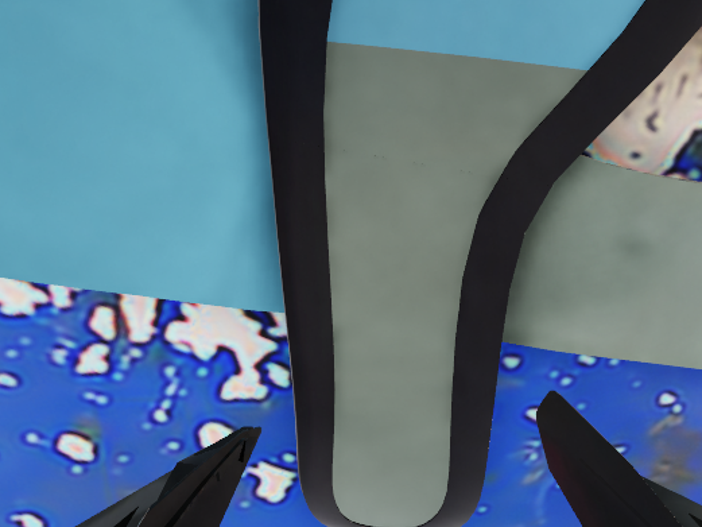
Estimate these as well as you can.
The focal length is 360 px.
<question>Work out how far point (368, 445) is from the camera's viewpoint. Give it in cm. Reply in plain English.</question>
<answer>In this image, the depth of point (368, 445) is roughly 9.7 centimeters.</answer>
<question>Work out how far point (433, 76) is from point (452, 163). Give it in cm. Reply in plain English.</question>
<answer>The distance from point (433, 76) to point (452, 163) is 1.8 centimeters.</answer>
<question>Estimate depth: point (376, 495). Give it in cm. Reply in plain English.</question>
<answer>From the viewpoint of this photo, point (376, 495) is 11.0 centimeters away.</answer>
<question>between point (271, 177) and point (54, 338) which is further from camera
Reply in plain English.</question>
<answer>Measured from the camera, the farther of point (271, 177) and point (54, 338) is point (54, 338).</answer>
<question>Tell me which of point (452, 163) and point (161, 392) sits nearer to the lens. Reply in plain English.</question>
<answer>When point (452, 163) and point (161, 392) are compared by distance to the camera, the closer is point (452, 163).</answer>
<question>How far apart, point to point, are point (161, 392) and point (376, 495) in cm? Reply in plain English.</question>
<answer>Straight-line distance, point (161, 392) to point (376, 495): 7.7 centimeters.</answer>
<question>How far back from the lens is point (433, 76) in cm? Reply in plain English.</question>
<answer>From the lens, point (433, 76) is about 6.8 centimeters away.</answer>
